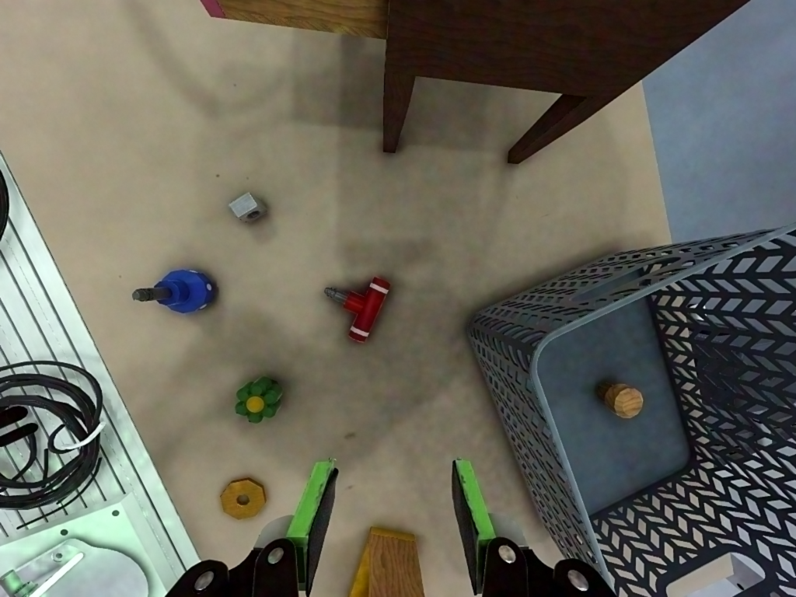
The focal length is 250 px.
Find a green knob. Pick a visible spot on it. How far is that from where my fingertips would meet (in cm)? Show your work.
Where the fingertips would meet: at (395, 470), depth ≈ 13.1 cm
Green knob: at (253, 403), depth ≈ 22.5 cm
Ahead = object depth - fingertip depth = 22.5 - 13.1 = 9.4 cm
Right of the fingertips ≈ -12.7 cm
Down from the fingertips ≈ 0.5 cm
Distance = √(ahead² + right² + down²) = √(9.4² + (-12.7)² + 0.5²) = 15.8 cm
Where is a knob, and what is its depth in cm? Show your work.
Location: (619, 404)
Edge pixels: (612, 411), (626, 384)
Span in the image = √((626 - 612)² + (411 - 384)²) = 30 px
Real span ≈ 3.2 cm
Distance from the camera = focal length × real span / span in the image = 250 × 3.2 / 30 = 26.7 cm
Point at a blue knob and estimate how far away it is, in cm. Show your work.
Location: (188, 293)
Edge pixels: (169, 307), (179, 269)
Span in the image = √((179 - 169)² + (307 - 269)²) = 39 px
Real span ≈ 3.5 cm
Distance from the camera = focal length × real span / span in the image = 250 × 3.5 / 39 = 22.4 cm
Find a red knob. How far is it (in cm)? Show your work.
Location: (366, 307)
Edge pixels: (324, 289), (377, 313)
Span in the image = √((377 - 324)² + (313 - 289)²) = 58 px
Real span ≈ 5.5 cm
Distance from the camera = focal length × real span / span in the image = 250 × 5.5 / 58 = 23.7 cm
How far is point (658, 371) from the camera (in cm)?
29.6
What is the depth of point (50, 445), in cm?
35.4
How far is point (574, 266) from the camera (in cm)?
28.1
